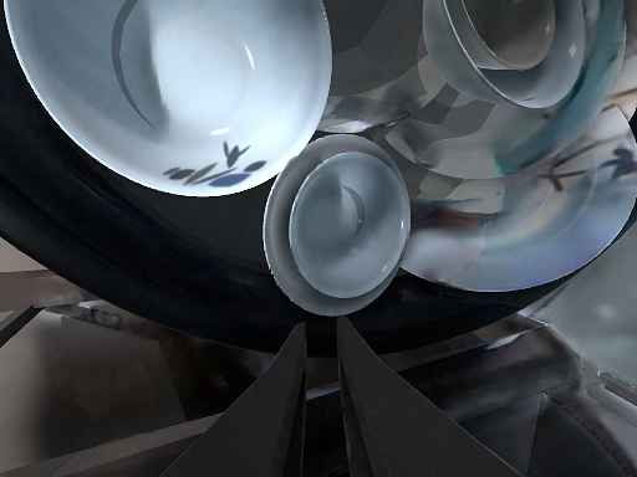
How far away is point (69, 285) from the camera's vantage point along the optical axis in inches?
35.18

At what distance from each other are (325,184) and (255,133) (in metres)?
0.066

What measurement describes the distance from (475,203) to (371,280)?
12.8cm

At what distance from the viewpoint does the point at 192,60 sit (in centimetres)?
20.5

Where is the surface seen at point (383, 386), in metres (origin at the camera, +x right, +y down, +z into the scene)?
(0.014, 0.031, 0.062)

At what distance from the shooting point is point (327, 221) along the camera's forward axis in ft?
0.844

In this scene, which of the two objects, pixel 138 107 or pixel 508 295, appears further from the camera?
pixel 508 295

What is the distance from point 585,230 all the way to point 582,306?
9.02 inches

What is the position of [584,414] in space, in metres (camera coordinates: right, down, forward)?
(0.370, 0.245, 0.411)

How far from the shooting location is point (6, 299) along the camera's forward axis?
858 mm

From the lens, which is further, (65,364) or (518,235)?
(65,364)

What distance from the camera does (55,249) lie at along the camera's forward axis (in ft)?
0.465

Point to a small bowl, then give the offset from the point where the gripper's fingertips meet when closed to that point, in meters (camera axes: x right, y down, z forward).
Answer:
[355, 260], offset (0.031, -0.017, 0.147)

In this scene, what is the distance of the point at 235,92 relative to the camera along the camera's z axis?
21.9 centimetres

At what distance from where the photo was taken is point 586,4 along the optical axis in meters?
0.241

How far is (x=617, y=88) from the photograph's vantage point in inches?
9.91

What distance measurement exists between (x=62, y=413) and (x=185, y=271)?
1.352m

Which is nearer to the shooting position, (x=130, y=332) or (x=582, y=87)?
(x=582, y=87)
